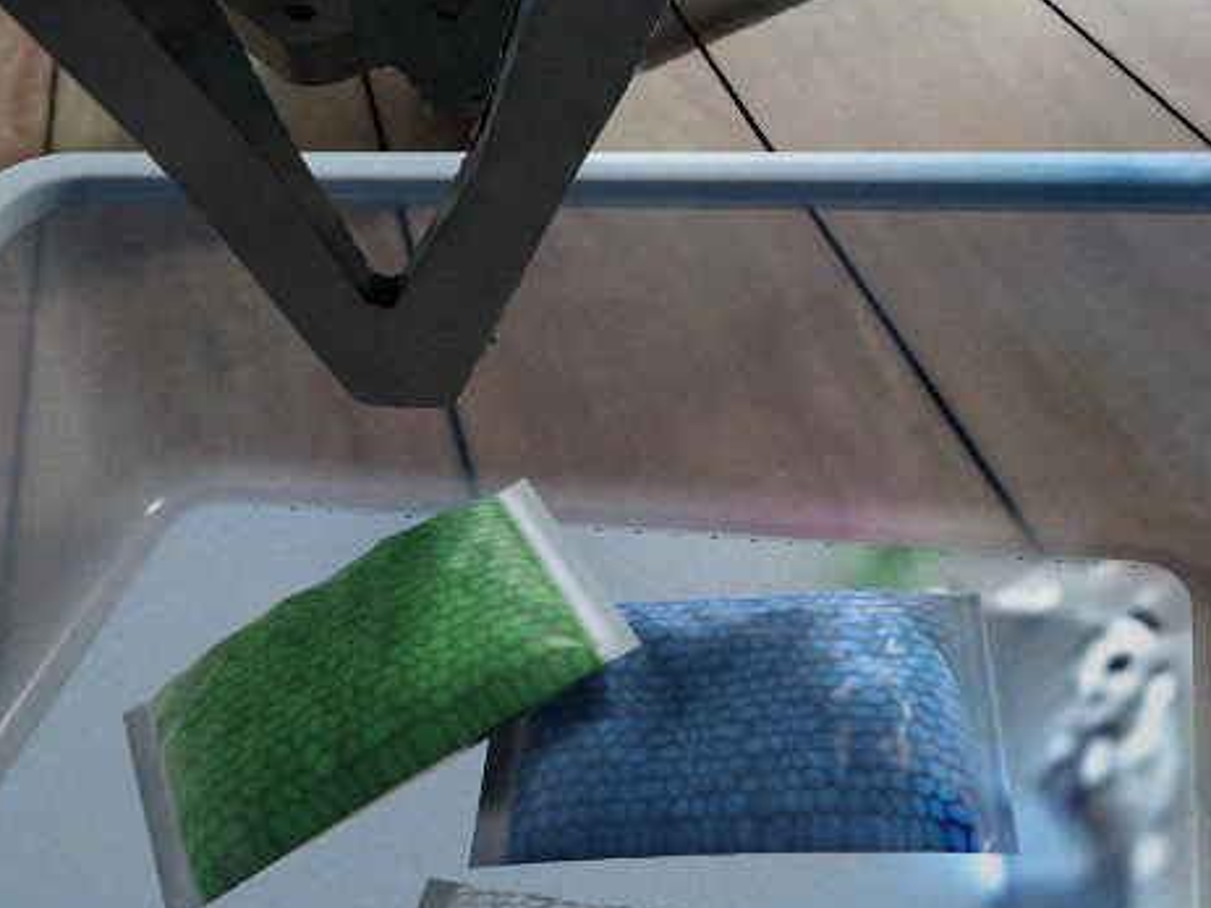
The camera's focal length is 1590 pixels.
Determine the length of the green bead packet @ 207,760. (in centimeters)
7.0 cm
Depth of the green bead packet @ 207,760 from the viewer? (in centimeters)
21.1 cm
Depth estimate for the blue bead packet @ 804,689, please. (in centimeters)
21.0 cm
